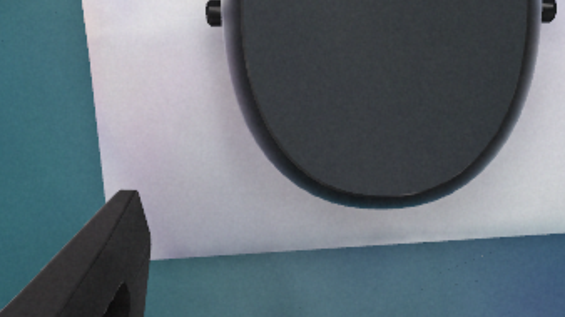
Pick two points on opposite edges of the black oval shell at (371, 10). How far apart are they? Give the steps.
Actual size ≈ 8.2 cm
Opposite edges: (205, 10), (556, 10)
Apparent size = 556 - 205 = 351 px
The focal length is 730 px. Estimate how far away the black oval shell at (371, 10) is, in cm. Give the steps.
Distance = focal length × actual size / apparent size = 730 × 8.2 / 351 = 17.1 cm
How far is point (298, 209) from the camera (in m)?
0.189
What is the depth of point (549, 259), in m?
0.194
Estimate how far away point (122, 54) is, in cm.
18.2
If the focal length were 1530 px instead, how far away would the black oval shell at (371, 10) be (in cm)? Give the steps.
Distance = focal length × actual size / apparent size = 1530 × 8.2 / 351 = 35.7 cm
